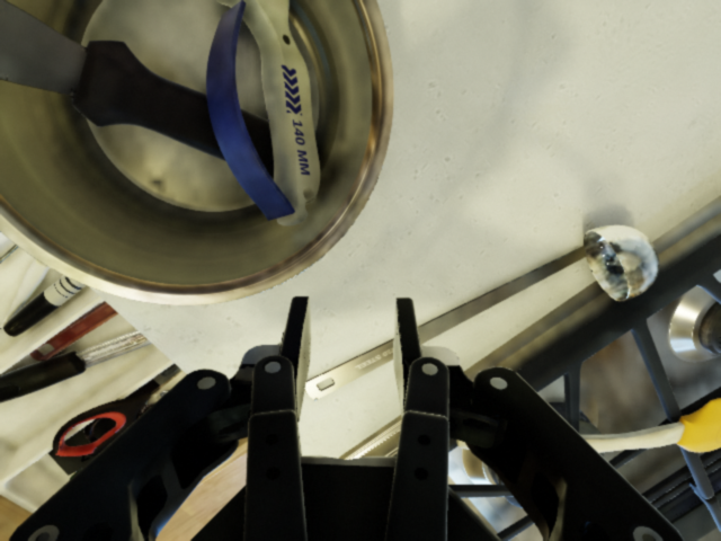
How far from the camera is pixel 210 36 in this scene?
0.810 ft

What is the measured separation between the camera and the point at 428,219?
322mm

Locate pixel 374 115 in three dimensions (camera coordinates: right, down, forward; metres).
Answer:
(0.006, -0.066, 0.187)

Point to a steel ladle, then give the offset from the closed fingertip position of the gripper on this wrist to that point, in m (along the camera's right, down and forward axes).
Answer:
(619, 266), offset (0.210, -0.021, 0.176)

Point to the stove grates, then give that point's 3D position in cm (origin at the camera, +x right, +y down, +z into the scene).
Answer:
(579,351), at (17.2, 6.3, 34.5)

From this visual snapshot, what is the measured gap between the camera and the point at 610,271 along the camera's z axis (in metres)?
0.36

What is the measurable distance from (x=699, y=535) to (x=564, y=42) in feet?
1.98

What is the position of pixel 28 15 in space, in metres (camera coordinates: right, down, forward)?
(-0.120, -0.092, 0.160)

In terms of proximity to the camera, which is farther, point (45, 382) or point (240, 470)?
point (240, 470)

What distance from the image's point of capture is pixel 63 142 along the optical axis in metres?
0.24

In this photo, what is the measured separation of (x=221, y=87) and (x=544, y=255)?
270mm

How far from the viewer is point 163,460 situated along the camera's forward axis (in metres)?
0.11

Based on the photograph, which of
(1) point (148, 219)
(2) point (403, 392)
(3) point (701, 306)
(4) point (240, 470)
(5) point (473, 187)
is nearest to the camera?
(2) point (403, 392)

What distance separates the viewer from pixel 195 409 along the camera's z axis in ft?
0.39

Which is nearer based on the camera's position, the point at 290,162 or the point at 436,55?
the point at 290,162

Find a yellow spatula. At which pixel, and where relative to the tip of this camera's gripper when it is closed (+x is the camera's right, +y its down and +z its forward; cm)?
(702, 426), offset (30.3, 11.9, 21.0)

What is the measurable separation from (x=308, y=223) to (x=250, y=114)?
6.6 cm

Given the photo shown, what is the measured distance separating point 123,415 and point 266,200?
1.128ft

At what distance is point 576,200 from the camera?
1.122 ft

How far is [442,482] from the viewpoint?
0.310ft
